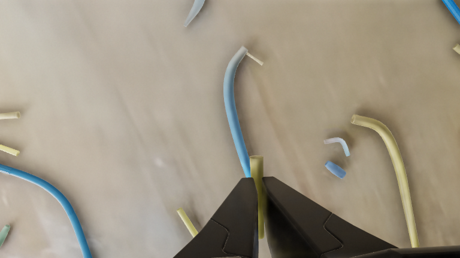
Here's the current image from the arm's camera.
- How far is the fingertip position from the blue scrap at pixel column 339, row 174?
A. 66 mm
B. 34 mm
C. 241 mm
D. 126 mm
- A.
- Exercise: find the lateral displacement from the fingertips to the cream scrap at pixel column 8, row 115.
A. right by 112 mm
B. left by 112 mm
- B.
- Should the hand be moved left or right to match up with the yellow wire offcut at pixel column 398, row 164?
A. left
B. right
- B.
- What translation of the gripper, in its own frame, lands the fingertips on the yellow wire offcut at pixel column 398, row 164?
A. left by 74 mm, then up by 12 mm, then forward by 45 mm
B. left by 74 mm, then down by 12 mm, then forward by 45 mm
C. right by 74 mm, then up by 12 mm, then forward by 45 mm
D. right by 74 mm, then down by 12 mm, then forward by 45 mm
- D.
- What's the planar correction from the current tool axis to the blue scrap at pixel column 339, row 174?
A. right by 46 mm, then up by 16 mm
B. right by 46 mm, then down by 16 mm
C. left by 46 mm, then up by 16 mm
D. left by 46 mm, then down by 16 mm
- B.
